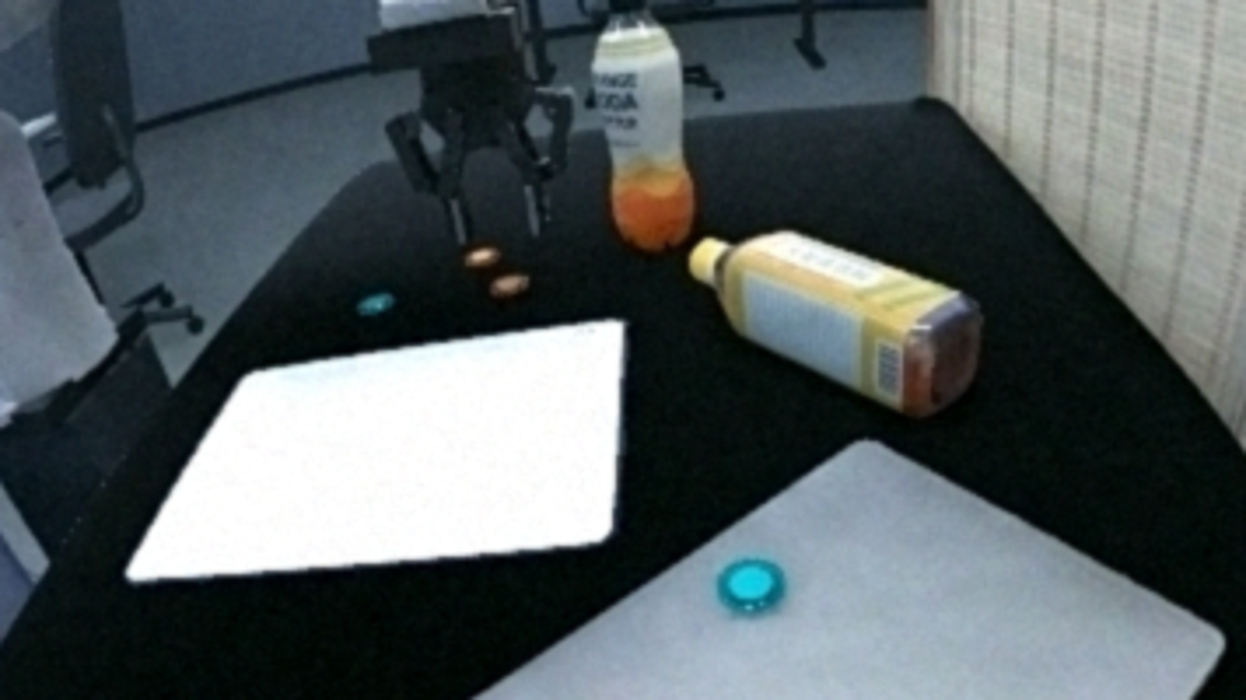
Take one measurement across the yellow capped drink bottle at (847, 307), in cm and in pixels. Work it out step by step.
Actual span ~ 7.2 cm
Opposite edges: (819, 370), (869, 259)
Span in the image = sqrt((869 - 819)**2 + (370 - 259)**2) = 122 px
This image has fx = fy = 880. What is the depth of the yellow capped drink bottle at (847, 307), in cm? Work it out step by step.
Distance = focal length * actual span / span in the image = 880 * 7.2 / 122 = 51.9 cm
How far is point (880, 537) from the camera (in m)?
0.392
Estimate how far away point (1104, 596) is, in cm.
34.8
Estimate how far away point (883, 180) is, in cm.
78.8
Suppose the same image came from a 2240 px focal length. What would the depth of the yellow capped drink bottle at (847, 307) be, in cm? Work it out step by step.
Distance = focal length * actual span / span in the image = 2240 * 7.2 / 122 = 132.2 cm
